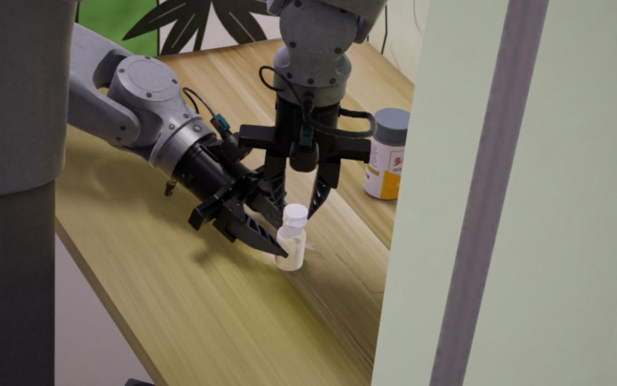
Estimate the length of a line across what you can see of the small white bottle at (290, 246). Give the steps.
True size ≈ 2.8 cm
Edges: (280, 245), (304, 248)
Size in the image = √((304 − 280)² + (248 − 245)²) = 24 px
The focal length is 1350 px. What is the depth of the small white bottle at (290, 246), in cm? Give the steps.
Distance = focal length × true size ÷ size in the image = 1350 × 2.8 ÷ 24 = 157.5 cm
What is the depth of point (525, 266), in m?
0.968
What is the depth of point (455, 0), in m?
0.801
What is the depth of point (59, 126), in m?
1.355
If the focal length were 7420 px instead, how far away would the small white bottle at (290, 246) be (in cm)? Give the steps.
Distance = focal length × true size ÷ size in the image = 7420 × 2.8 ÷ 24 = 865.7 cm
